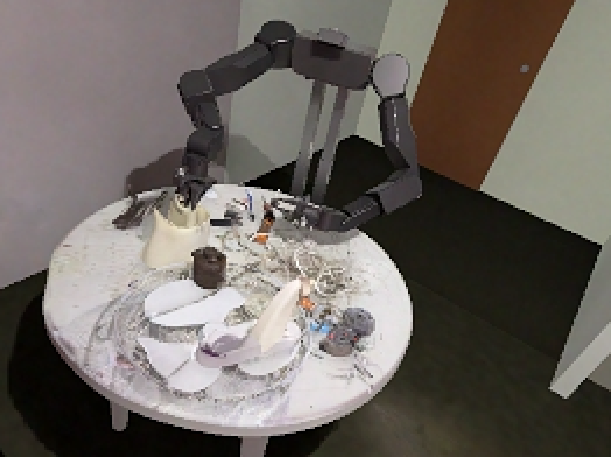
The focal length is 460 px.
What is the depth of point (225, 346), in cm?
105.6
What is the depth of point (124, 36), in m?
2.080
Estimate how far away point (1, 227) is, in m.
2.080
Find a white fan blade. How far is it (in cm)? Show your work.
Position in the image: (220, 301)
Edge pixels: (144, 299), (228, 314)
Span in the image = √((228 - 144)² + (314 - 299)²) = 85 px
True span ≈ 22.6 cm
Distance from the camera = focal length · true span / span in the image = 460 · 22.6 / 85 = 122.3 cm
